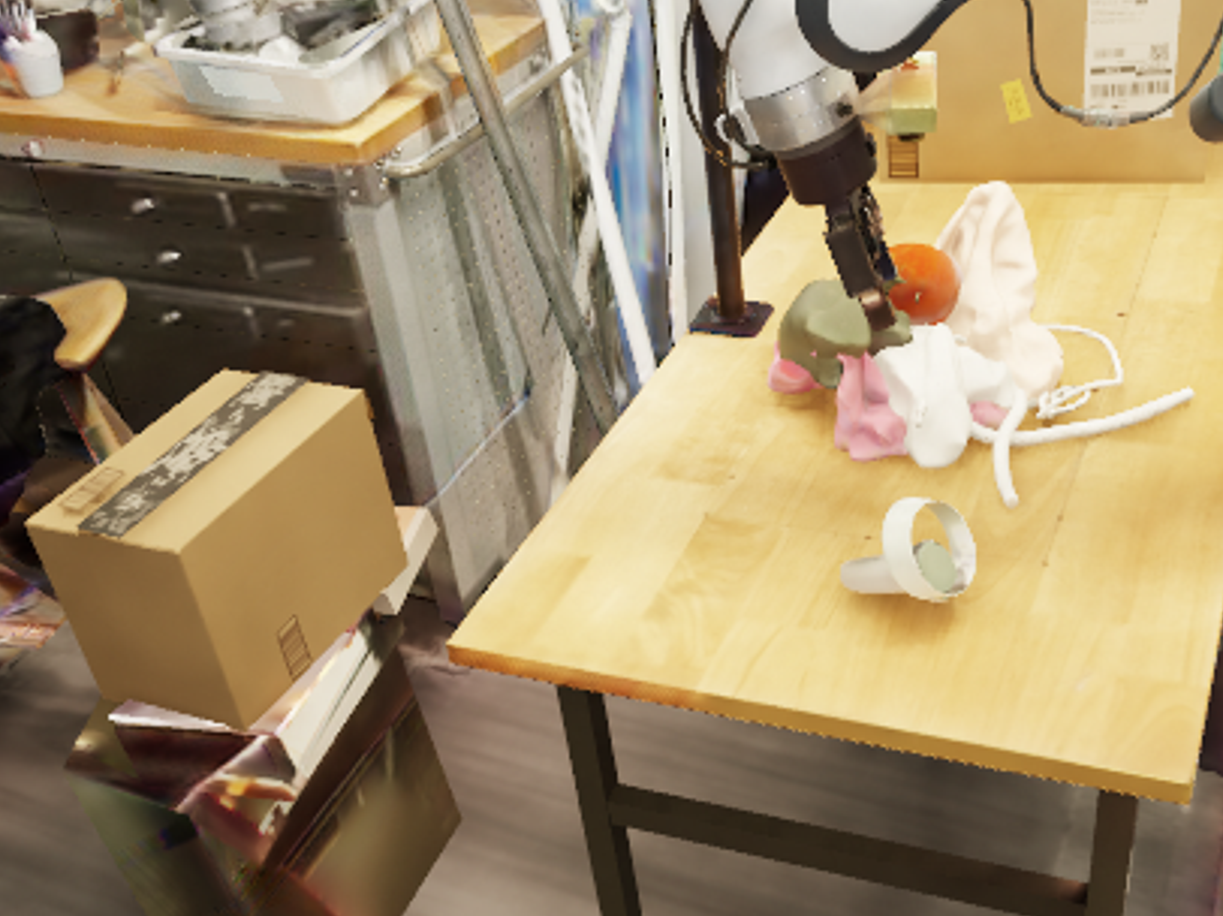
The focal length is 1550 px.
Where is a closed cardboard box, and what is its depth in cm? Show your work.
Position in the image: (248, 519)
Edge pixels: (87, 664), (376, 442)
Apparent span = √((376 - 87)² + (664 - 442)²) = 364 px
Real span ≈ 41.3 cm
Depth = focal length × real span / apparent span = 1550 × 41.3 / 364 = 175.9 cm
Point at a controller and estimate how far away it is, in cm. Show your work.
Position in the image: (923, 567)
Edge pixels: (905, 590), (917, 497)
Apparent span = √((917 - 905)² + (590 - 497)²) = 94 px
Real span ≈ 7.3 cm
Depth = focal length × real span / apparent span = 1550 × 7.3 / 94 = 120.4 cm
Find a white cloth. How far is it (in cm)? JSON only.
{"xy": [947, 390], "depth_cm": 142.2}
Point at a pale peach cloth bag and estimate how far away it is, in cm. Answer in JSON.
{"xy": [992, 332], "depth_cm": 146.3}
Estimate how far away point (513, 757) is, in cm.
246.5
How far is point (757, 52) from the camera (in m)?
1.173
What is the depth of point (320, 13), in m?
2.211
